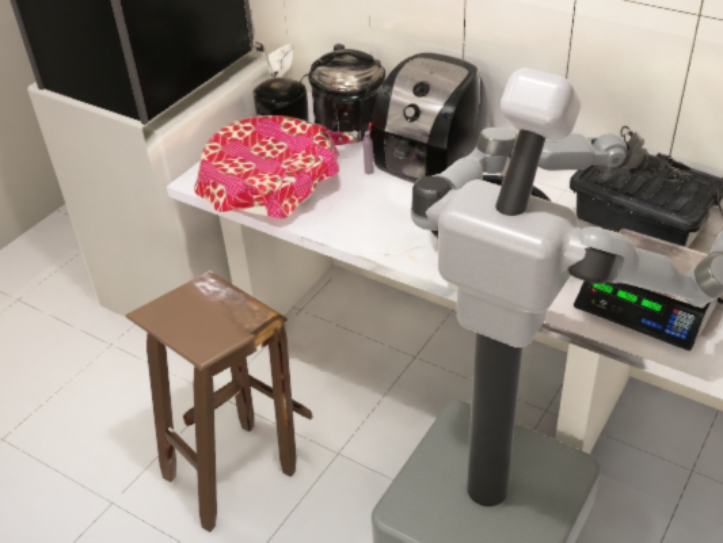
Prompt: Length of the straight line joining the surface at (444, 175) and the brown wooden seat at pixel (227, 322)? Round it. Spell it out.
Response: Eighty-eight centimetres

Prompt: What's the additional depth of the surface at (708, 410) compared with the brown wooden seat at pixel (227, 322)? Round it. Spell it out.
Response: Sixty centimetres

Prompt: which is nearer, the surface at (417, 299) or the surface at (444, 175)
Response: The surface at (444, 175)

Prompt: How far off is the surface at (609, 254) from whoever took this picture? Round it. Spell it out.
Response: Two hundred one centimetres

Prompt: Work out how far the surface at (537, 443) is from the camera's viewpoint. Round it. Spell it out.
Response: Two hundred ninety-six centimetres

Prompt: What distance is the surface at (262, 367) from the camera at? Round it. Spell it out.
Response: Three hundred sixty-three centimetres

Prompt: 390 centimetres: is the surface at (598, 507) farther than that from the camera?
Response: No

